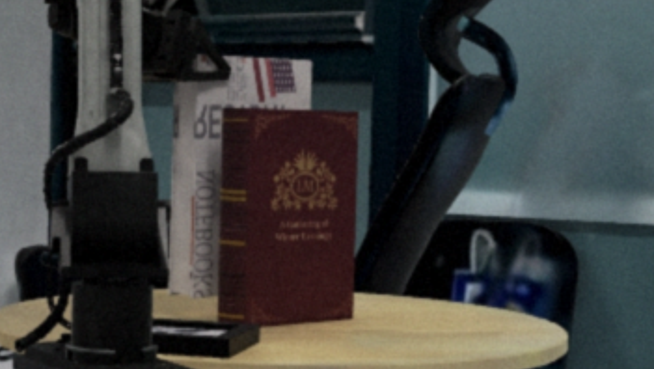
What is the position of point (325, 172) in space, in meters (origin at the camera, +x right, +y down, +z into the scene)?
(-0.002, -0.013, 1.700)

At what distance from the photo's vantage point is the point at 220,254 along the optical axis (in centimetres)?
164.8

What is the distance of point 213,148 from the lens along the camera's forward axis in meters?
1.694

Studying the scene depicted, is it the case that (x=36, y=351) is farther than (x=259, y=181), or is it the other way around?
(x=259, y=181)

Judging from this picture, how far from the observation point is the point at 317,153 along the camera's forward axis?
1.692 metres

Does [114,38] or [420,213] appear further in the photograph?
[420,213]

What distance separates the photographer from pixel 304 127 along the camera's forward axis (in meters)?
1.677

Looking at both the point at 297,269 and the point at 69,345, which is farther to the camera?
the point at 297,269

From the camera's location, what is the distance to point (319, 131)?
66.61 inches

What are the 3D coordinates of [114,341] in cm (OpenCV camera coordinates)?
(-15.9, 11.8, 120.1)

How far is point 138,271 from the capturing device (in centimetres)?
121.4

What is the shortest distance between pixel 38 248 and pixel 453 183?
1251mm

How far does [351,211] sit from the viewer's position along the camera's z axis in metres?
1.730

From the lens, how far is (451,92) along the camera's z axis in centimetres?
232.7

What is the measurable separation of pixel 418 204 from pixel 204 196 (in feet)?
2.424

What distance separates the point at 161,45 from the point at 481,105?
2.854 feet

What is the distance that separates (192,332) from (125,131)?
1.079 feet
